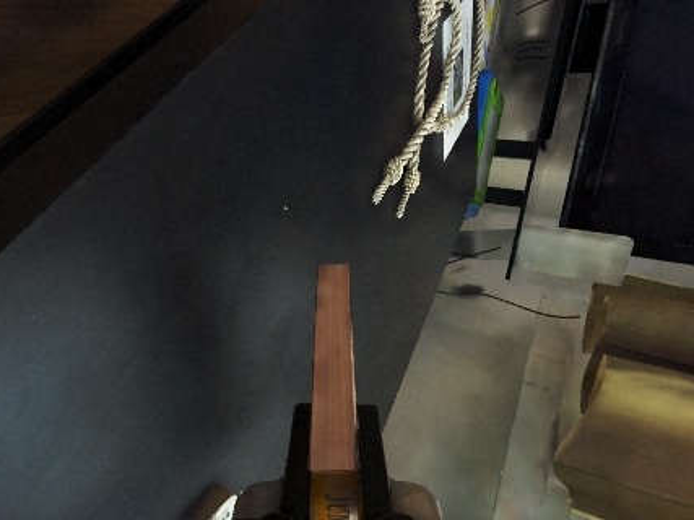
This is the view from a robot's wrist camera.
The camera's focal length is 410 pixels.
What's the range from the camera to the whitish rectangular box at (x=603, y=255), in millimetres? 880 mm
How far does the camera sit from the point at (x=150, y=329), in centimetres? 19.0 cm
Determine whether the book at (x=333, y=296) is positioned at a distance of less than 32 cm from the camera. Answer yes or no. Yes
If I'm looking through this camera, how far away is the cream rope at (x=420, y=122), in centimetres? 43.4 cm
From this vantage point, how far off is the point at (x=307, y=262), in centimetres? 30.9 cm
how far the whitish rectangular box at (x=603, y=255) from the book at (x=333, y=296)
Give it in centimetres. 89.2 cm
